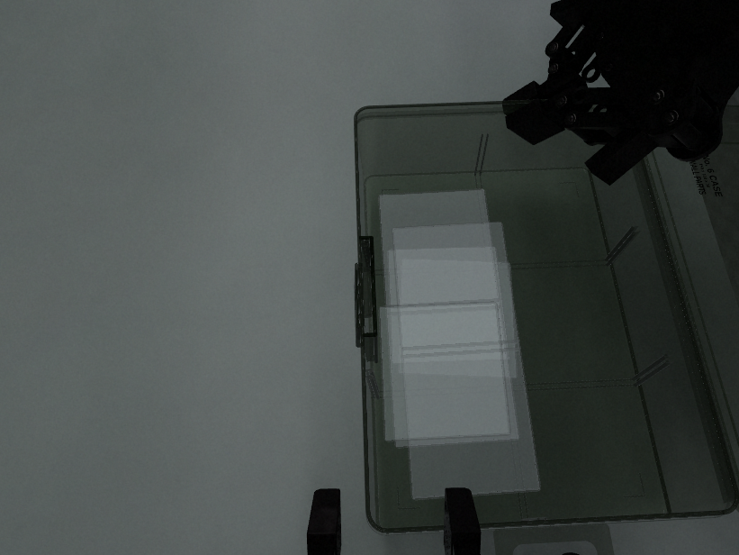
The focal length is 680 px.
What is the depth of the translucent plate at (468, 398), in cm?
25.7
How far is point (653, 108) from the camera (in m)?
0.23
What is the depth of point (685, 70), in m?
0.23
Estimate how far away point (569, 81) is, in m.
0.27
